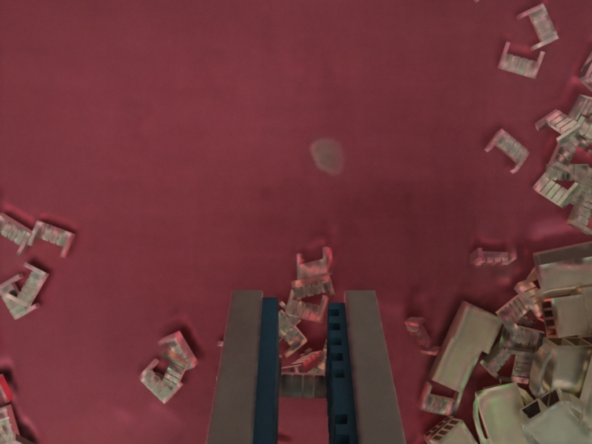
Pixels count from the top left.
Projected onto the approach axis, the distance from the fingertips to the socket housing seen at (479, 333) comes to two inches.
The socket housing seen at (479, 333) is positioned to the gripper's right.
